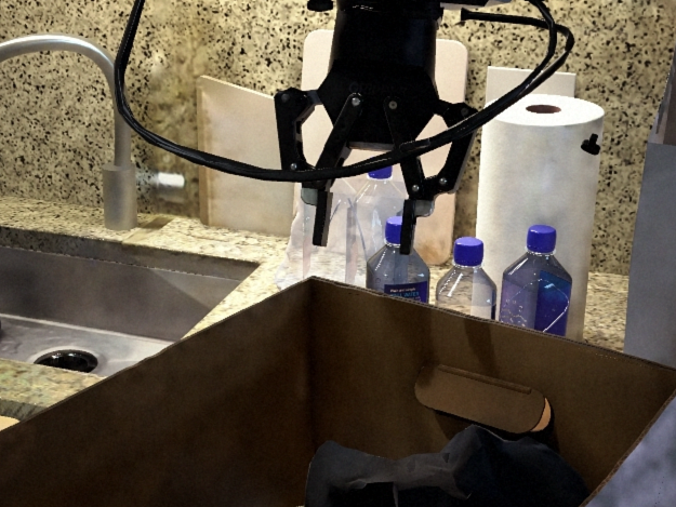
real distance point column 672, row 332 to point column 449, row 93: 0.7 m
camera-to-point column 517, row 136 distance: 1.3 m
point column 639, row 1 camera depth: 1.6 m
